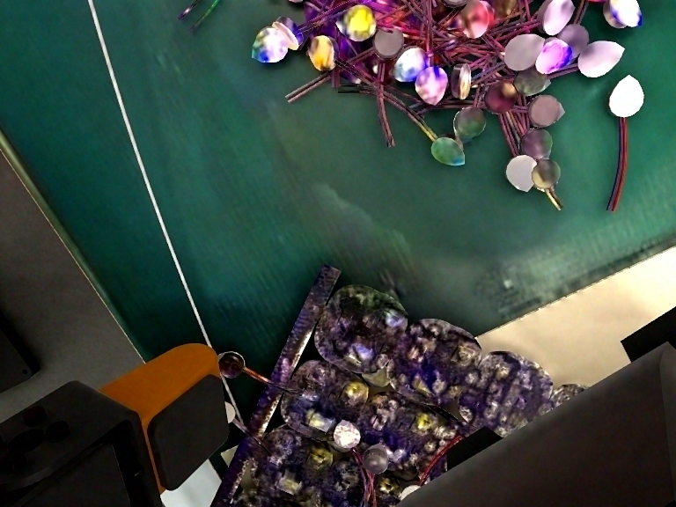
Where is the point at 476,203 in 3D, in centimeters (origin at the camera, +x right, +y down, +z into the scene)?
(3.8, -1.4, 12.5)

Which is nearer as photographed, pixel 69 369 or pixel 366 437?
pixel 366 437

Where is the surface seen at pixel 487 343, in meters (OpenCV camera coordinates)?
(0.043, 0.026, 0.133)

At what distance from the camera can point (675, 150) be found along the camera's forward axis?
117mm

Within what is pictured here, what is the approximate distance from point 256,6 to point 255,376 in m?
0.102

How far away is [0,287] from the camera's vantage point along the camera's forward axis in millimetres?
563

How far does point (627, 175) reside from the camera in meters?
0.120

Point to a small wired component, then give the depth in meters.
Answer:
(371, 459), 0.138 meters

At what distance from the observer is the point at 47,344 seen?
580mm

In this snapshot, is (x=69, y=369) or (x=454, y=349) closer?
(x=454, y=349)

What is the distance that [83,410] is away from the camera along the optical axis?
0.317 ft

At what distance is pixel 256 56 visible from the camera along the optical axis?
11.4cm

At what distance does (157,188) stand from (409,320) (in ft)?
0.269

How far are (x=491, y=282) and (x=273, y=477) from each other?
0.304 feet

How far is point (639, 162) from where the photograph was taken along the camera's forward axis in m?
0.119

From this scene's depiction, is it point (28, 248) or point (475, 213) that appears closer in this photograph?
point (475, 213)

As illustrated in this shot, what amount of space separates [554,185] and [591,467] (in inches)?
4.56

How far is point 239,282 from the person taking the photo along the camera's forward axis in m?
0.136
